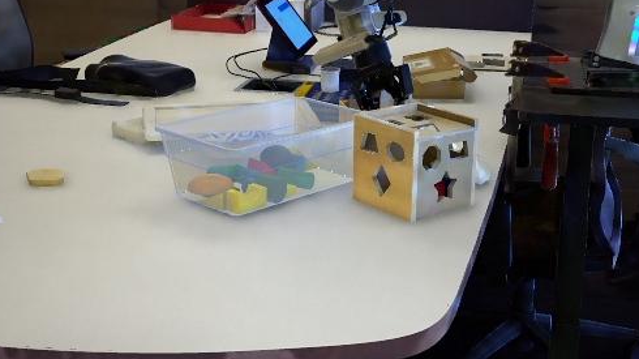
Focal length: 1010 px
The black bag near [166, 75] — depth in feet? Round it.
About 8 ft
i need the depth for the wooden shape sorter cube near [377, 175]
Answer in feet. Round it.
About 5 ft
Say the depth of the tablet screen near [292, 45]. Answer in feet. Round it.
About 8 ft
From this vantage point, how far off is the clear plastic box near [247, 178] in feet? Round it.
About 5 ft
Along the viewing direction, how far away is the spot at [530, 313] in feet? Round it.
About 8 ft
Find the distance between the spot at [277, 12] and the camera. Answer in feet. Round it.
About 8 ft
How far is the black bag near [166, 75] to the spot at [394, 176] in feet? Round it.
About 3 ft
The spot at [633, 39] further away than the spot at [447, 22]? True or false?
False
